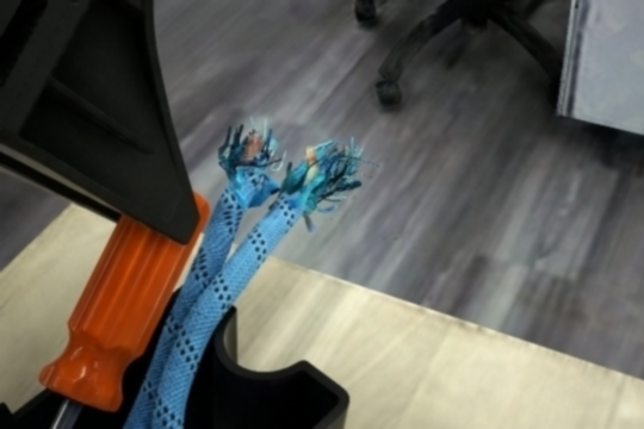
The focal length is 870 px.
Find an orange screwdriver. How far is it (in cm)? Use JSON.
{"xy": [116, 314], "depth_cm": 31.0}
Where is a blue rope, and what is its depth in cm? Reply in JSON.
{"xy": [227, 284], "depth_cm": 35.5}
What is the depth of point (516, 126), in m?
1.88
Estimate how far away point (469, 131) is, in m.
1.87
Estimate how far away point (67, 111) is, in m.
0.29
